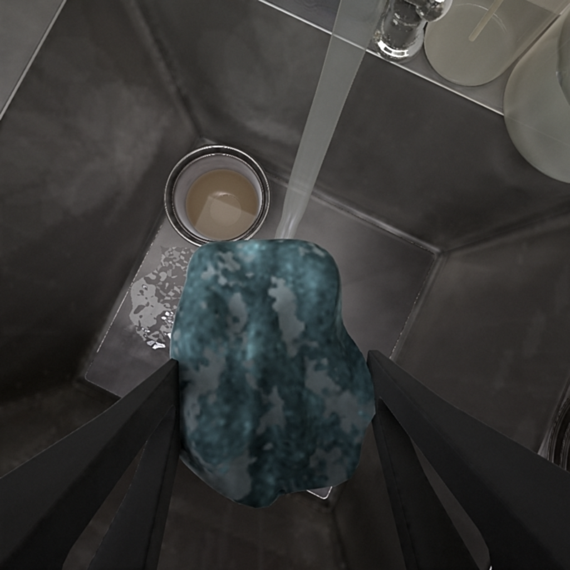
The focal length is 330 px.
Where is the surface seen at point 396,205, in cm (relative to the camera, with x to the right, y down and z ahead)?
(17.6, -12.6, 52.7)

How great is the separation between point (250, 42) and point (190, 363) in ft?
1.174

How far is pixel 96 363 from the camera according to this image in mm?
584

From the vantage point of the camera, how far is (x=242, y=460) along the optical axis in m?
0.096

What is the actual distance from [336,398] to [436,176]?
0.385 meters

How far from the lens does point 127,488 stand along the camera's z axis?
406mm

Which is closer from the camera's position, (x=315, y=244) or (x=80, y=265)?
(x=315, y=244)

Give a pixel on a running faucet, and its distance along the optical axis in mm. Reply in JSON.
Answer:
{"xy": [313, 142], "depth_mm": 140}

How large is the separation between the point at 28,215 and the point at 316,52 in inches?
12.92

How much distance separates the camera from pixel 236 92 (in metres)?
0.432

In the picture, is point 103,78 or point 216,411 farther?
point 103,78

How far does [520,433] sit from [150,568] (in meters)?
0.320

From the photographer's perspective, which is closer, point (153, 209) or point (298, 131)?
point (298, 131)

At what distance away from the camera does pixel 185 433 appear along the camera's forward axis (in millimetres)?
96

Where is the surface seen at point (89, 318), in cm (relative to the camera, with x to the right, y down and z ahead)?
(-31.6, 5.4, 53.7)

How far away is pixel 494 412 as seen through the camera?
0.325 meters

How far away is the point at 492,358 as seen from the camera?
1.190ft

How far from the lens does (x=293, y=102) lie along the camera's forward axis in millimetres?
397
